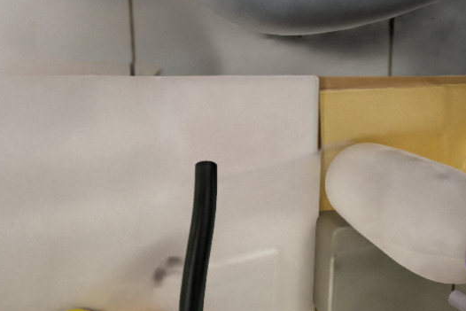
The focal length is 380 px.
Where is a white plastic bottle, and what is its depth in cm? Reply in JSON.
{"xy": [430, 218], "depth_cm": 21.4}
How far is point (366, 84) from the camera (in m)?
0.33
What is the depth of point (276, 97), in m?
0.32
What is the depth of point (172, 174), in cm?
31.7
